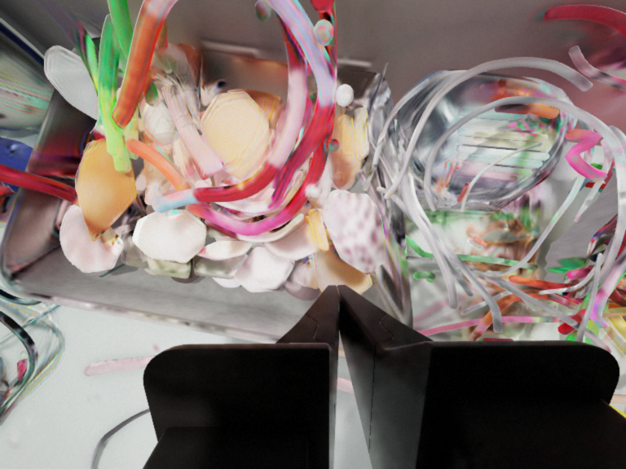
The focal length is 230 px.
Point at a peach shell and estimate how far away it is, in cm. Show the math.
Position in the image: (245, 122)
Edges: (214, 154), (261, 108)
Apparent size = √((261 − 214)² + (154 − 108)²) = 66 px
Physical size ≈ 4.8 cm
Distance from the camera = focal length × physical size ÷ apparent size = 230 × 4.8 ÷ 66 = 16.7 cm
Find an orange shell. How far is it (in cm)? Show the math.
Position in the image: (103, 186)
Edges: (94, 140), (114, 221)
Apparent size = √((114 − 94)² + (221 − 140)²) = 83 px
Physical size ≈ 6.0 cm
Distance from the camera = focal length × physical size ÷ apparent size = 230 × 6.0 ÷ 83 = 16.6 cm
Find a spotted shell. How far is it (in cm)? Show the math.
Position in the image: (358, 249)
Edges: (341, 193), (374, 269)
Apparent size = √((374 − 341)² + (269 − 193)²) = 83 px
Physical size ≈ 5.9 cm
Distance from the camera = focal length × physical size ÷ apparent size = 230 × 5.9 ÷ 83 = 16.3 cm
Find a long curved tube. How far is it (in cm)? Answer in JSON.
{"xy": [152, 33], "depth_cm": 11.0}
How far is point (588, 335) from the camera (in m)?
0.10
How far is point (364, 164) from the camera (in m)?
0.19
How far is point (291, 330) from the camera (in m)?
0.06
